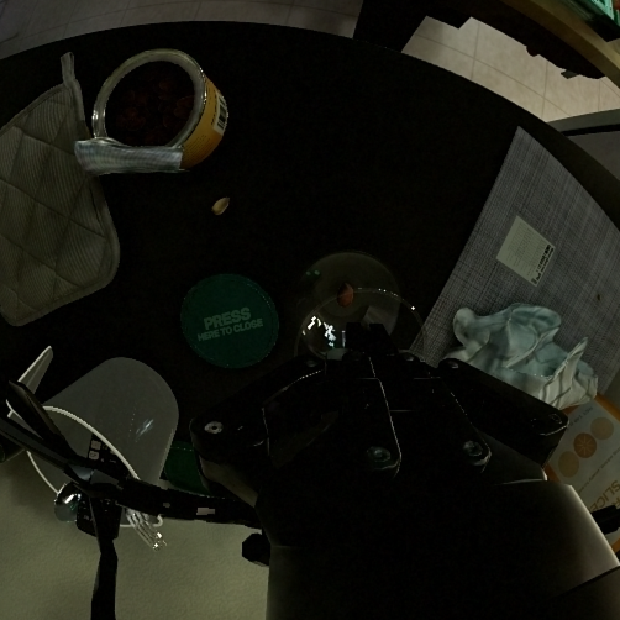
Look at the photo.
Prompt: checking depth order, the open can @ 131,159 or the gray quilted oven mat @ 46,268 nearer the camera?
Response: the open can

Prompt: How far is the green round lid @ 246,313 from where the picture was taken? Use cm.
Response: roughly 26.3 cm

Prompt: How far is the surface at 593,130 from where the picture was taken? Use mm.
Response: roughly 443 mm

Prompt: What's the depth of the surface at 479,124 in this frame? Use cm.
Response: roughly 21.7 cm

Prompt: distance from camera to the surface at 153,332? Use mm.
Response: roughly 276 mm

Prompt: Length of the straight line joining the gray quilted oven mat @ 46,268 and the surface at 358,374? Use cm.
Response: roughly 30.2 cm

